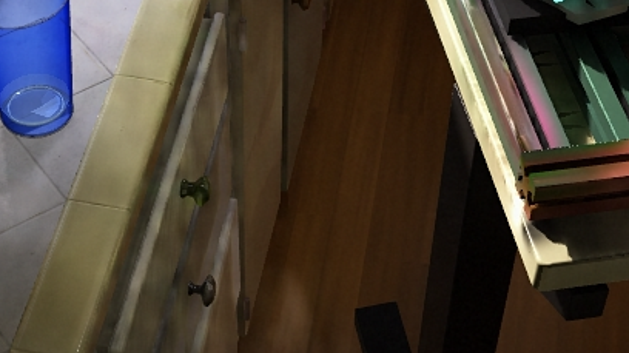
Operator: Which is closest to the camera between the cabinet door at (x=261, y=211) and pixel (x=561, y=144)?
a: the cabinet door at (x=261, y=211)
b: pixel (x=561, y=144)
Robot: b
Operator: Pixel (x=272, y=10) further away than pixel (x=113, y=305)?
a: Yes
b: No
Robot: a
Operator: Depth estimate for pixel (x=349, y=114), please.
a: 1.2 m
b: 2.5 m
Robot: b
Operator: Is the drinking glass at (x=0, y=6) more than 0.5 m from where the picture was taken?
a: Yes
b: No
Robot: a
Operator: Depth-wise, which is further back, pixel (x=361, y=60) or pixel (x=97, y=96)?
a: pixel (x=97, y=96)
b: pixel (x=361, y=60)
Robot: b
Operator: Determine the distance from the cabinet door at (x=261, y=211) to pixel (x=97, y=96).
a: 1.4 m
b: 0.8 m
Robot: b
